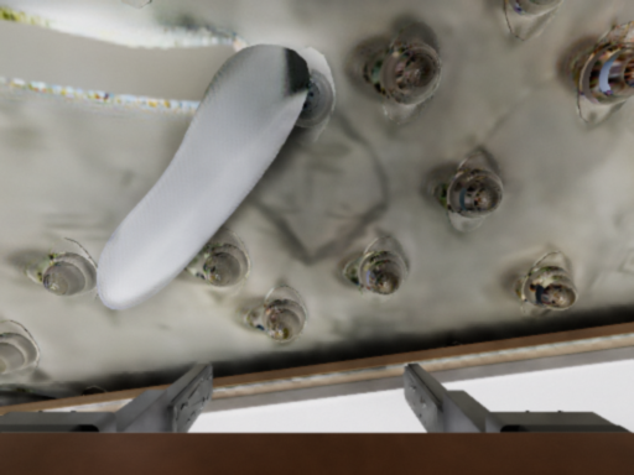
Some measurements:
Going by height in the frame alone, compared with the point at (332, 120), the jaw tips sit lower.
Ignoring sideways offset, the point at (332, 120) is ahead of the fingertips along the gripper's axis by 0.7 inches.
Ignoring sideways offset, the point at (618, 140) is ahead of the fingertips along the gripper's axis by 0.8 inches.
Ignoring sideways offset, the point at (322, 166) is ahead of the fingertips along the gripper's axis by 1.0 inches.
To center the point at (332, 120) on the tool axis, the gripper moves 0.5 inches right and 5.0 inches up.
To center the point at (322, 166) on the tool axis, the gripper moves 0.3 inches right and 4.2 inches up.
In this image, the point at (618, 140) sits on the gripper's right.
